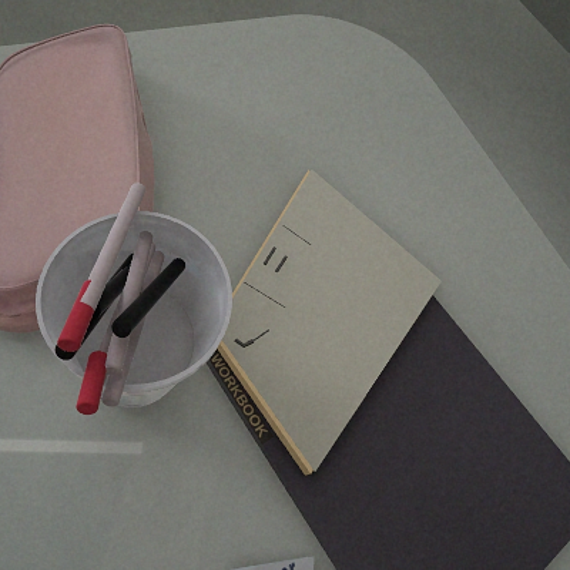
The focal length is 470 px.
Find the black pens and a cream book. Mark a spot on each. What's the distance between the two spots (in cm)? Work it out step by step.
Black pens: at (140, 308), depth ≈ 19.7 cm
Cream book: at (284, 308), depth ≈ 34.5 cm
Difference in the image plane ≈ 8.0 cm
Depth difference = 34.5 - 19.7 = 14.8 cm
Total distance = sqrt(difference in the image plane^2 + depth difference^2) = sqrt(8.0^2 + 14.8^2) = 16.8 cm
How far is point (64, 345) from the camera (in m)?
0.167
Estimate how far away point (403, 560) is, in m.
0.295
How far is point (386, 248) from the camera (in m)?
0.384
